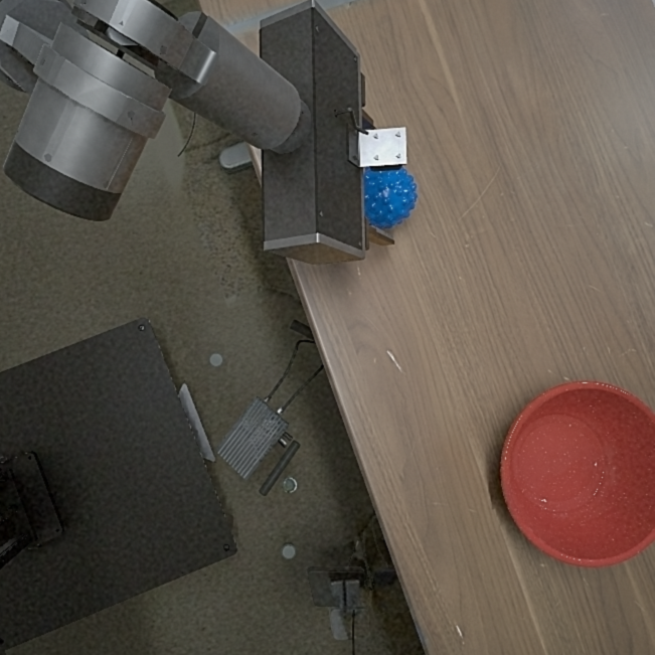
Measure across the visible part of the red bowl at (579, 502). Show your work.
Real span ≈ 16.4 cm
Edge pixels: (577, 381), (577, 566)
Span in pixels = 566 - 381 = 185 px
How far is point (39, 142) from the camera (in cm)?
23.5
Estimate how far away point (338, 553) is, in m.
1.384
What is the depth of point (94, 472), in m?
1.044
